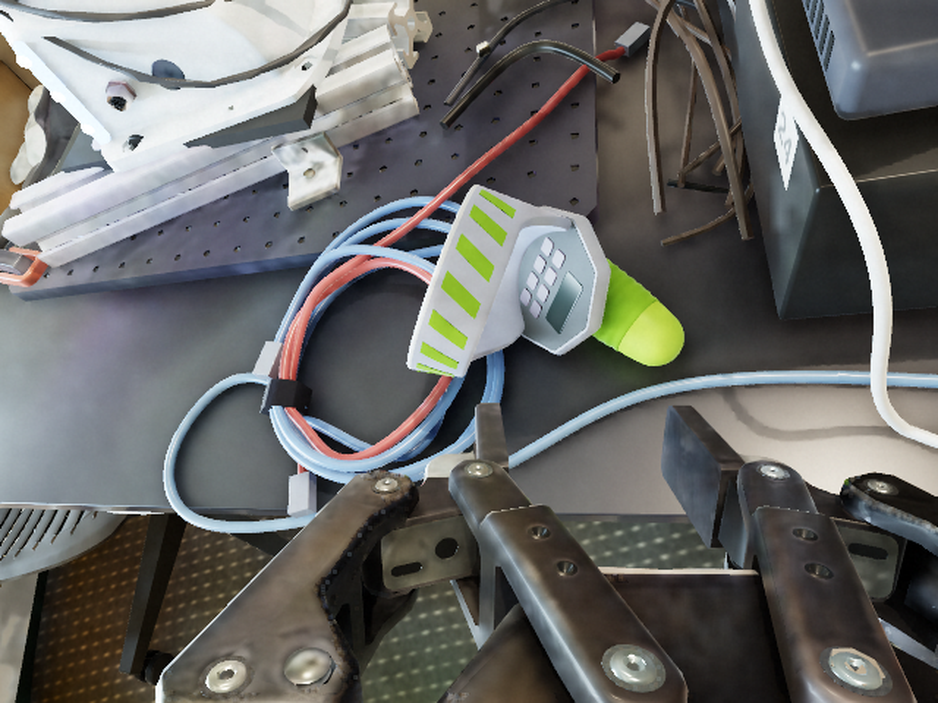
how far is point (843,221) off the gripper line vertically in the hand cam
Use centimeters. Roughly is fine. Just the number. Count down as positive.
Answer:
-5
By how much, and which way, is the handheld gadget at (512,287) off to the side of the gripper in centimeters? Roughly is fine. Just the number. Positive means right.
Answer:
-1
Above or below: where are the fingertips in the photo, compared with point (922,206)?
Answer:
below
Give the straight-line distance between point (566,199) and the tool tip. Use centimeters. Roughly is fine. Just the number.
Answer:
20
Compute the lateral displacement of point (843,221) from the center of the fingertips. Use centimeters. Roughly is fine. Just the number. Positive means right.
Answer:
10
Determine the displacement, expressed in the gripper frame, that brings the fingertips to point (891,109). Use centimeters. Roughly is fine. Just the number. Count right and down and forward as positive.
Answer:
(10, -9, 4)
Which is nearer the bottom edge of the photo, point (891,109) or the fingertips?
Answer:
the fingertips
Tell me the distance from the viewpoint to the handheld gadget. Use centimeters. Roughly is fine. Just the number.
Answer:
31
